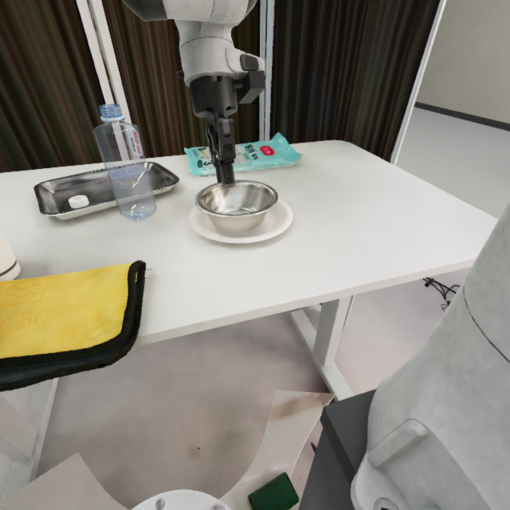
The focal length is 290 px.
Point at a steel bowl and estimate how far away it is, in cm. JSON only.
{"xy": [235, 202], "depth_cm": 53.5}
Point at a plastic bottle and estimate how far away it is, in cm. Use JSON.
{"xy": [130, 158], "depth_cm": 44.5}
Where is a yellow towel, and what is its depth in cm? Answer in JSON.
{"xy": [103, 326], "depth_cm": 31.2}
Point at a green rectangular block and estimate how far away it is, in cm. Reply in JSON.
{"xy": [272, 500], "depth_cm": 67.3}
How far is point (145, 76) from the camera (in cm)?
79.3
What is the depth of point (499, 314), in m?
0.118
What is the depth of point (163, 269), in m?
0.407
